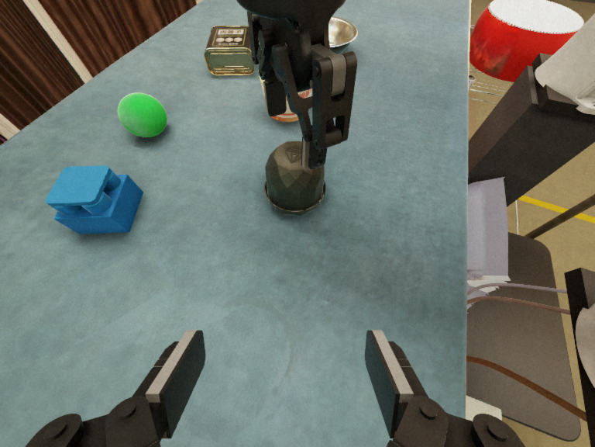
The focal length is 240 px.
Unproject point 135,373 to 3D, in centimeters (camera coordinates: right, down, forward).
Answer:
(-15.4, 14.3, 22.9)

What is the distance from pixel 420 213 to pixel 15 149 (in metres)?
0.621

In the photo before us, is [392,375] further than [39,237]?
No

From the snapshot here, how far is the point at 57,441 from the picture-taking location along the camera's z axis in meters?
0.072

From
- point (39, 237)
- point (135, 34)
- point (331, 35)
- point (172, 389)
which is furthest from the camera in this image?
point (135, 34)

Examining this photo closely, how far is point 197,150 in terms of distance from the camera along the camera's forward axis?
14.86 inches

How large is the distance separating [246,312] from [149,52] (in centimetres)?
60.5

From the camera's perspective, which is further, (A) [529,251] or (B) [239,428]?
(A) [529,251]

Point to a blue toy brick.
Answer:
(102, 199)

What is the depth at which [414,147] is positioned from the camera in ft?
1.257

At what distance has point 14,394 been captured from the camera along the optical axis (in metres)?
0.221

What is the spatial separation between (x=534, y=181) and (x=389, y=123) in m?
0.428

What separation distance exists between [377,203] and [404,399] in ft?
0.872

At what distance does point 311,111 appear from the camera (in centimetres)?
42.7

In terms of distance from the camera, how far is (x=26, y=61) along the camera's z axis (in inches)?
26.75

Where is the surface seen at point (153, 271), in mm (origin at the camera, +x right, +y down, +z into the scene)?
(-168, 55, 280)

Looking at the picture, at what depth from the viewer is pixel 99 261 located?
285mm

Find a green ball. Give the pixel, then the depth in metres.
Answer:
(135, 113), 0.346 metres

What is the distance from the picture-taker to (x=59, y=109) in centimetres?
43.0
